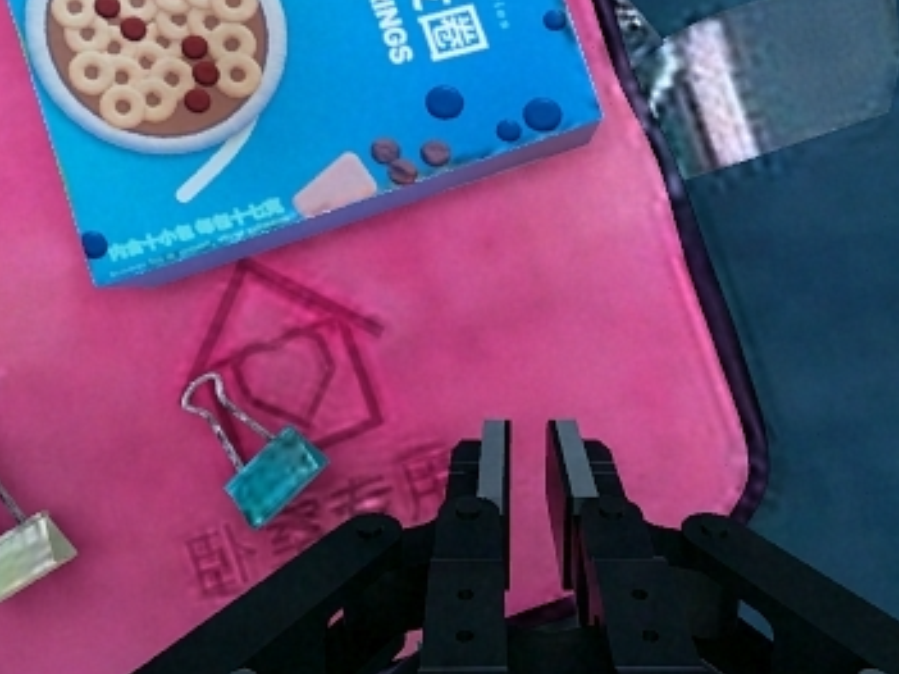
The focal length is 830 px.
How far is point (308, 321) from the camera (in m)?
0.29
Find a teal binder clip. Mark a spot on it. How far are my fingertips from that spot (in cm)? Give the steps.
Where the fingertips would meet: at (529, 468), depth ~ 19.7 cm
Teal binder clip: at (285, 472), depth ~ 28.3 cm
Forward = object depth - fingertip depth = 28.3 - 19.7 = 8.6 cm
Right of the fingertips ~ -7.8 cm
Down from the fingertips ~ 2.1 cm
Total distance = sqrt(forward**2 + right**2 + down**2) = sqrt(8.6**2 + (-7.8)**2 + 2.1**2) = 11.8 cm
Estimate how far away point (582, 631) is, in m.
0.13
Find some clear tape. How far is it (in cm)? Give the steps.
Position in the image: (715, 111)
Edges: (653, 112), (898, 30)
Size in the image = sqrt((898 - 653)**2 + (112 - 30)**2) = 258 px
Real size ~ 9.2 cm
Depth = focal length * real size / size in the image = 830 * 9.2 / 258 = 29.6 cm
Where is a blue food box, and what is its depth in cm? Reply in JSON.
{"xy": [242, 78], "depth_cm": 25.6}
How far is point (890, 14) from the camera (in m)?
0.30
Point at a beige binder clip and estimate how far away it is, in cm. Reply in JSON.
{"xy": [37, 536], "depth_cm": 28.6}
